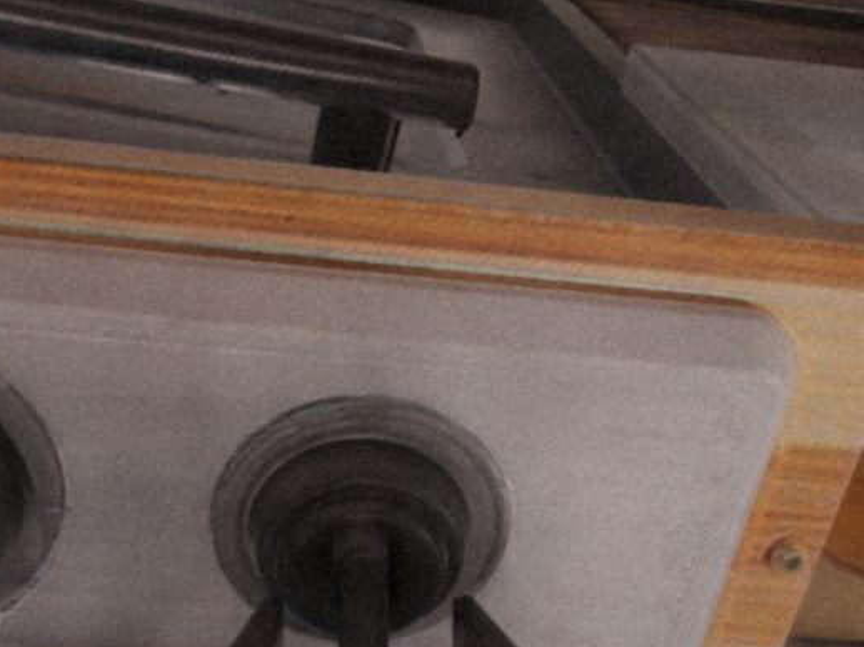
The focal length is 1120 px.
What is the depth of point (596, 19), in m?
0.458
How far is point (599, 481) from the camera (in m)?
0.184
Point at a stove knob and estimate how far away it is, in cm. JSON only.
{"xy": [359, 584], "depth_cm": 16.5}
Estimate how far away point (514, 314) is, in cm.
17.4
